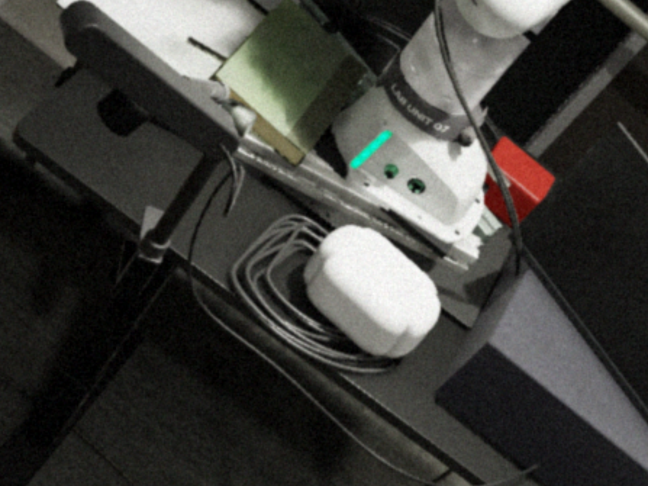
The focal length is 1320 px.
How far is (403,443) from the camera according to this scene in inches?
109.09

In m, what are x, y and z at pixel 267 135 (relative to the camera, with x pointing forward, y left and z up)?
(1.585, 0.066, 0.127)

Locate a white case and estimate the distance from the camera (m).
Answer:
(400, 316), 1.470 m

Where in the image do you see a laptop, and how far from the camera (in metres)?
(629,308), 1.499 metres

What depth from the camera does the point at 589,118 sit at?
2691 millimetres

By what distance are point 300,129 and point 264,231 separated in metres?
0.131

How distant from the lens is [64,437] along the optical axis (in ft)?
7.488

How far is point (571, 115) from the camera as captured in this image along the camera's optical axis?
2.681 m

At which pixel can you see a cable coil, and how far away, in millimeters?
[287,247], 1562 millimeters

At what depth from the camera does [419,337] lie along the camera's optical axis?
4.902ft

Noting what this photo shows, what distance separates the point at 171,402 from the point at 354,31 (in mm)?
936

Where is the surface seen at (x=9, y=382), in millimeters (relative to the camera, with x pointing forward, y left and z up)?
(2389, 553, -247)

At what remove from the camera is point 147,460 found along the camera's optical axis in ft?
7.997

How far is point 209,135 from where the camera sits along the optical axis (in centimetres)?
104.4

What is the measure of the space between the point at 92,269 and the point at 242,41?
1070 mm

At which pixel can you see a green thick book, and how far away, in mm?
(284,60), 1648 mm

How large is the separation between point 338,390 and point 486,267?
3.593 feet

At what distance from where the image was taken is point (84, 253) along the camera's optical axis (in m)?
2.658
